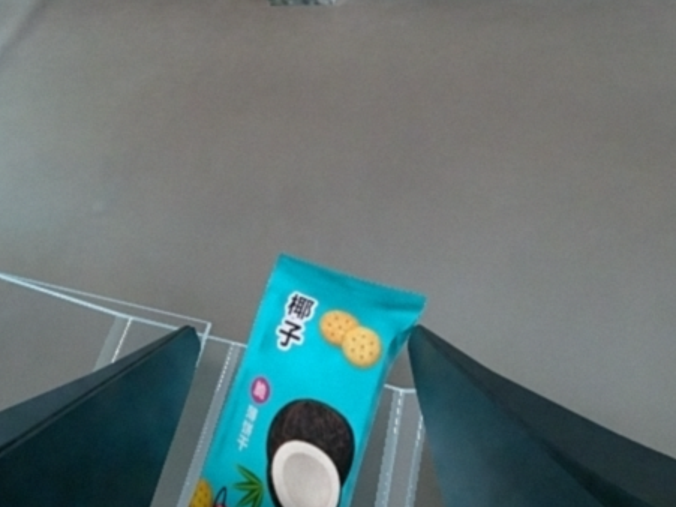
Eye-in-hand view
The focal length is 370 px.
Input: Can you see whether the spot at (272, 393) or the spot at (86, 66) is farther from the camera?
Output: the spot at (86, 66)
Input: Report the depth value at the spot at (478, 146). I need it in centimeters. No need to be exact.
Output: 27 cm
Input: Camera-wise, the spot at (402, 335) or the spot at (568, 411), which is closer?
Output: the spot at (568, 411)
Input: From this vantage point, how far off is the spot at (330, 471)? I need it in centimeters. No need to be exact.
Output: 11 cm
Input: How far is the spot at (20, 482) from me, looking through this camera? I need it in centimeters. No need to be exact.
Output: 5 cm
